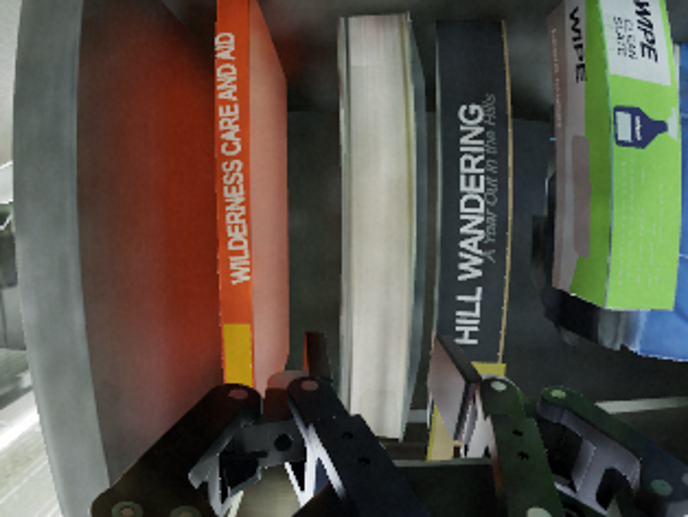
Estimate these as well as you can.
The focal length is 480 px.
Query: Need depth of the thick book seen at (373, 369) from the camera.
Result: 232 mm
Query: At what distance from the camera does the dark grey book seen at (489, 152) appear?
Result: 220 mm
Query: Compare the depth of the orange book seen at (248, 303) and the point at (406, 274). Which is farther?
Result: The point at (406, 274)
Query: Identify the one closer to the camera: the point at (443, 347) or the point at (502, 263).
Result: The point at (443, 347)
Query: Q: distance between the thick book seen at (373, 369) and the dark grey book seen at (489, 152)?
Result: 121 mm
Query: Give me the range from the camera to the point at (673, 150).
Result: 151 mm
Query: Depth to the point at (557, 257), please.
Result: 204 mm
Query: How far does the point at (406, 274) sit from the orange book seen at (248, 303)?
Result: 78 mm
